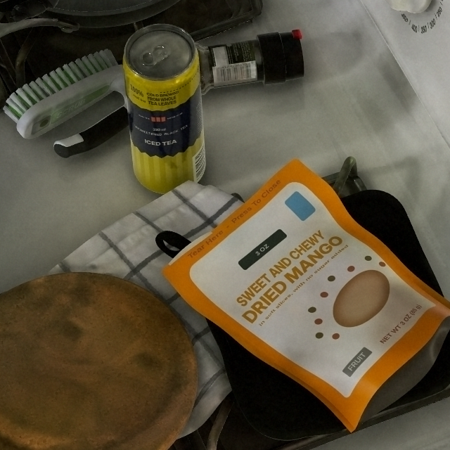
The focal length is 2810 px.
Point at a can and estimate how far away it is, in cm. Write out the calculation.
Position in the image: (163, 138)
Endpoints: (127, 111), (201, 105)
Span in the image = √((201 − 127)² + (111 − 105)²) = 74 px
Physical span ≈ 5.7 cm
Distance from the camera = focal length × physical span ÷ span in the image = 2810 × 5.7 ÷ 74 = 216.4 cm
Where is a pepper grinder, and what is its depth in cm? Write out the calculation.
Position in the image: (227, 69)
Endpoints: (247, 40), (254, 82)
Span in the image = √((254 − 247)² + (82 − 40)²) = 43 px
Physical span ≈ 3.4 cm
Distance from the camera = focal length × physical span ÷ span in the image = 2810 × 3.4 ÷ 43 = 222.2 cm
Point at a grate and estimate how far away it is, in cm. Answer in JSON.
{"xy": [348, 172], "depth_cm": 216.6}
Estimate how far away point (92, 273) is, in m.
2.093
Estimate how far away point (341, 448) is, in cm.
206.5
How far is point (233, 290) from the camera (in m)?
2.064
